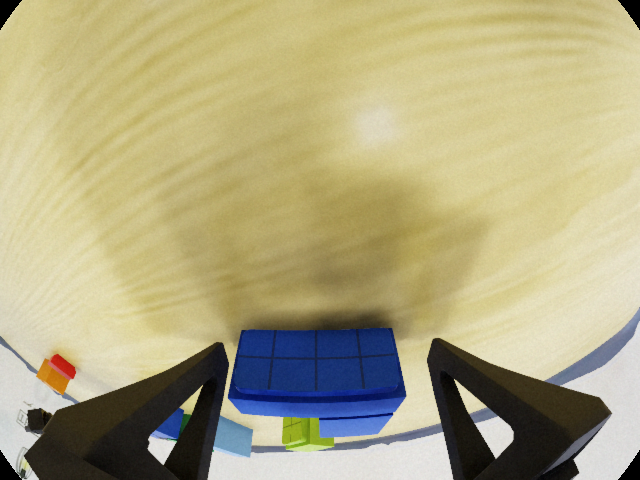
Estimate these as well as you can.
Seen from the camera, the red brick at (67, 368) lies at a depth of 16.2 cm.
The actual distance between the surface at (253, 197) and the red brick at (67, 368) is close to 30.3 cm.
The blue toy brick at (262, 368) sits 8.5 cm from the camera.
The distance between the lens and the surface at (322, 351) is 9.1 cm.
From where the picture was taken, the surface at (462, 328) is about 10.9 cm away.
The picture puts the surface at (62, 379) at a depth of 18.3 cm.
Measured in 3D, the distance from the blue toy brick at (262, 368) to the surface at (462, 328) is 9.2 cm.
